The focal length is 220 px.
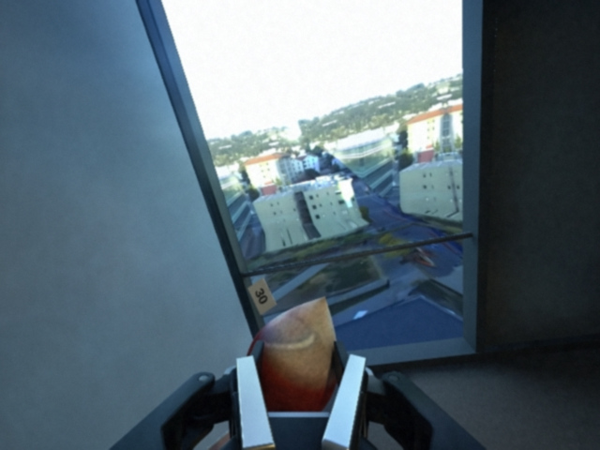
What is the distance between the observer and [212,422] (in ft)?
0.375

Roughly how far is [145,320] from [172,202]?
46.3 centimetres

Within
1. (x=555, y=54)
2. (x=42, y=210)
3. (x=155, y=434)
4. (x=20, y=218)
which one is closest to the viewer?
(x=155, y=434)

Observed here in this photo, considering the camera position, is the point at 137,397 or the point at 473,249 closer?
the point at 137,397

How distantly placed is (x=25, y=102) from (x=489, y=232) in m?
1.954

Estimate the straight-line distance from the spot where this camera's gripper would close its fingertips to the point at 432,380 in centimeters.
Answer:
186.0

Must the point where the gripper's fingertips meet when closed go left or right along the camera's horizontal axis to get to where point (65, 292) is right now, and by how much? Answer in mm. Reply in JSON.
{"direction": "left", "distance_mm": 534}

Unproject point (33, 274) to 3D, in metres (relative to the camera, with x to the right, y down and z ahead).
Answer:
(-0.550, 0.101, 0.455)

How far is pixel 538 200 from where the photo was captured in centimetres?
124.6

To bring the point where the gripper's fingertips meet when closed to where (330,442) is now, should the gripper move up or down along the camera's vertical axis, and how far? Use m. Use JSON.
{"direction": "up", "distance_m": 0.026}

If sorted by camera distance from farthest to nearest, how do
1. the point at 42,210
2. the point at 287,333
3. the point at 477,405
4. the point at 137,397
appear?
the point at 477,405, the point at 137,397, the point at 42,210, the point at 287,333

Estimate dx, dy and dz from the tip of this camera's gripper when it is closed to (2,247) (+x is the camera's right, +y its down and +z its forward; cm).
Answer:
(-56.4, -5.7, 24.7)

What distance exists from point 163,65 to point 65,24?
18.60 inches

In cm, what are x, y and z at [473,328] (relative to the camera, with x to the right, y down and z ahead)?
(118.2, 70.4, 150.1)

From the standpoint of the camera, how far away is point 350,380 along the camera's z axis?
10.6 centimetres

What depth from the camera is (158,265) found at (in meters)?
0.789

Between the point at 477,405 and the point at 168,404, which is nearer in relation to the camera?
the point at 168,404

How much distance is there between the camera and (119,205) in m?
0.680

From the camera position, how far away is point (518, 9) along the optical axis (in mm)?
1002

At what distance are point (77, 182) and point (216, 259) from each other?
2.280ft

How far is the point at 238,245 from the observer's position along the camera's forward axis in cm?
152.1

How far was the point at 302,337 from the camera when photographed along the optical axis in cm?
15.8

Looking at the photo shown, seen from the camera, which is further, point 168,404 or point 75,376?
point 75,376

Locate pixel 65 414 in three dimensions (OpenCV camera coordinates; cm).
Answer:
(-49.2, 39.8, 46.3)

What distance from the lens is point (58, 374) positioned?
1.526 ft

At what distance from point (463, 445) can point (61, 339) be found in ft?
2.373

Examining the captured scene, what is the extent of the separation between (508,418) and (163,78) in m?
2.515
